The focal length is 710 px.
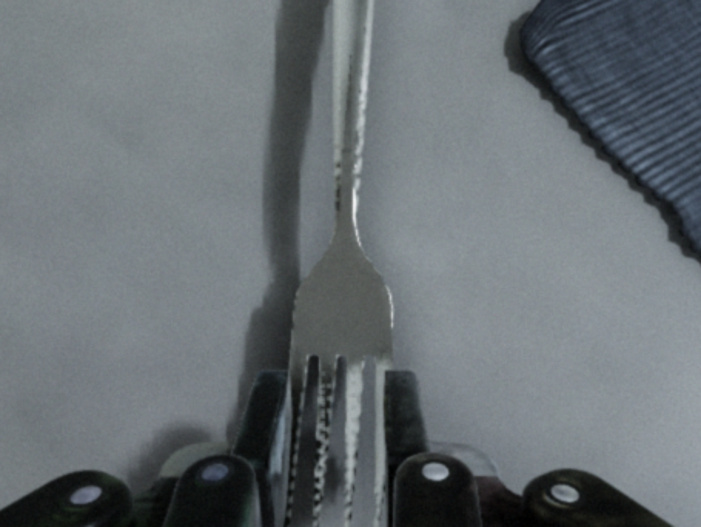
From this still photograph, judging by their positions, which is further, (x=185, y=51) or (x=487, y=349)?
(x=185, y=51)

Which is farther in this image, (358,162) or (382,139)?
(382,139)

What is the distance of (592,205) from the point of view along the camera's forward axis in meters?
0.201

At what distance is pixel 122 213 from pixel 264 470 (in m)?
0.113

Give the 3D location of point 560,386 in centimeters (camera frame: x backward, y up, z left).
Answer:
(-18.2, -3.1, -5.4)

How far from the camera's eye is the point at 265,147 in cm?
21.4

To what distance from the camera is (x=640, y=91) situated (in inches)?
8.25

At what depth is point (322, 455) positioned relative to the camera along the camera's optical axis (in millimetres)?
152

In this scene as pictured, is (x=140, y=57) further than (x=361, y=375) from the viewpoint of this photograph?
Yes

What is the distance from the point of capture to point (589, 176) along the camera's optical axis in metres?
0.205

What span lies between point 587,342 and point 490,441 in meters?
0.037

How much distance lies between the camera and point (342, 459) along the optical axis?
177 mm

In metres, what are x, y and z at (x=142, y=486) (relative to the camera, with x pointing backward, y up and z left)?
(-0.178, -0.055, 0.051)

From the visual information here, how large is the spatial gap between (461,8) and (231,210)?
100mm

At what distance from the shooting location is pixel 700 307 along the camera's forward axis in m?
0.188

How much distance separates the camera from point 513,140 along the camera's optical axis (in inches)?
8.30

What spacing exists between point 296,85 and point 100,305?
0.088 m

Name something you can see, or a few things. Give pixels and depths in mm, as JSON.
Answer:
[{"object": "silver fork", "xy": [328, 322], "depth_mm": 174}]
